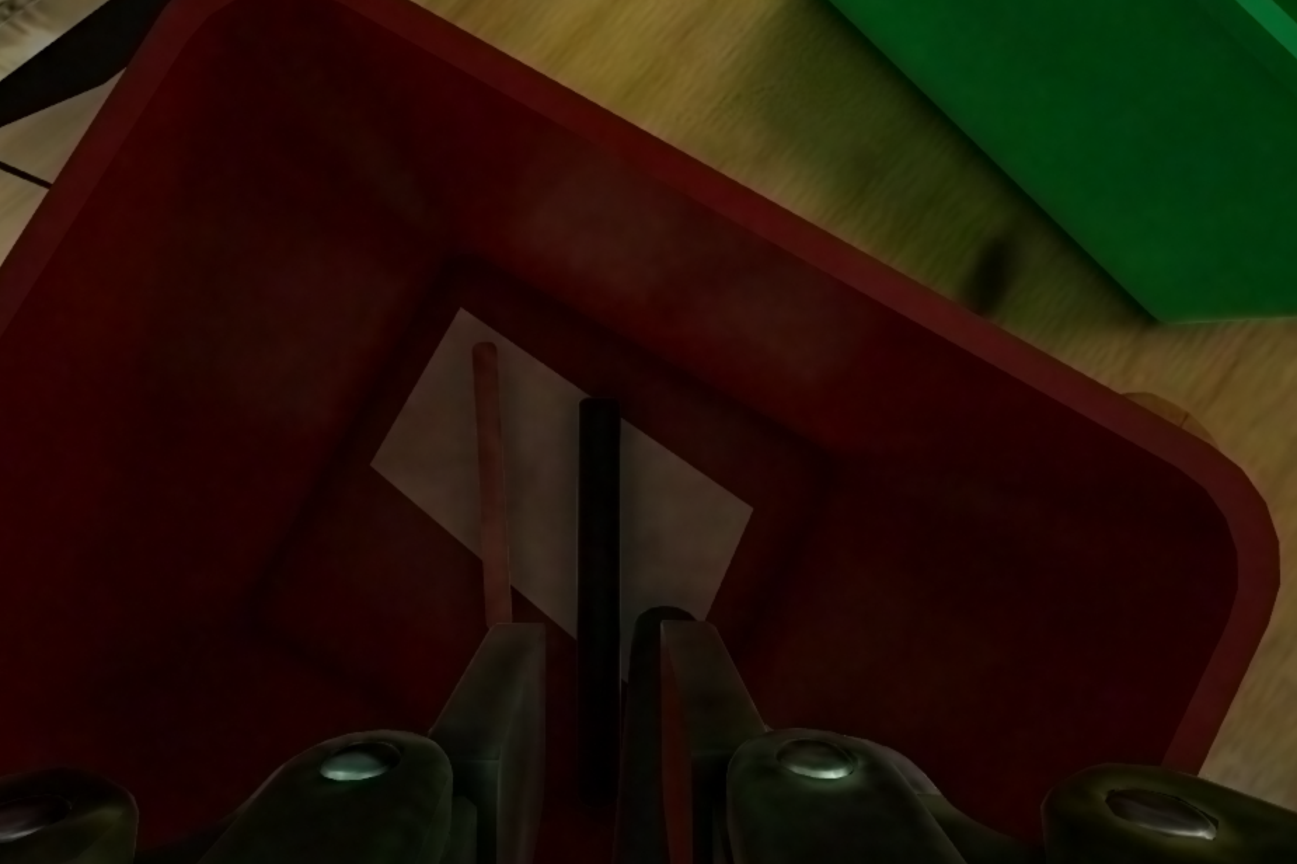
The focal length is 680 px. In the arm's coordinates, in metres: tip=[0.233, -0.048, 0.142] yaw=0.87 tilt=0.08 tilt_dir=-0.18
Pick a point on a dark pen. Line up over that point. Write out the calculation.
Dark pen: pixel (596, 459)
Where the gripper would land: (597, 567)
Gap right in the picture: about 0.000 m
Gap up in the picture: about 0.025 m
Picture right, in the arm's axes = (cos(yaw), sin(yaw)) = (cos(0.87), sin(0.87)) = (0.645, 0.764)
Picture up, in the arm's axes = (-sin(yaw), cos(yaw)) = (-0.764, 0.645)
Move = gap right * picture right + gap up * picture up = 0.000 * (0.645, 0.764) + 0.025 * (-0.764, 0.645) = (-0.019, 0.016) m
New position = tip + move = (0.233, -0.048) + (-0.019, 0.016) = (0.214, -0.032) m
Length of the move = sqrt((-0.019)^2 + 0.016^2) = 0.025 m
Lined up before the move (within 0.02 m)? 0.025 >= 0.02, so no
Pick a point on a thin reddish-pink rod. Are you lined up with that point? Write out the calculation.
Thin reddish-pink rod: pixel (494, 477)
Where the gripper would land: (597, 567)
Gap right in the picture: about -0.023 m
Gap up in the picture: about 0.020 m
Picture right, in the arm's axes = (cos(yaw), sin(yaw)) = (cos(0.87), sin(0.87)) = (0.645, 0.764)
Picture up, in the arm's axes = (-sin(yaw), cos(yaw)) = (-0.764, 0.645)
Move = gap right * picture right + gap up * picture up = -0.023 * (0.645, 0.764) + 0.020 * (-0.764, 0.645) = (-0.030, -0.005) m
New position = tip + move = (0.233, -0.048) + (-0.030, -0.005) = (0.203, -0.053) m
Length of the move = sqrt((-0.030)^2 + (-0.005)^2) = 0.030 m
Lined up (within 0.02 m)? 0.030 >= 0.02, so no
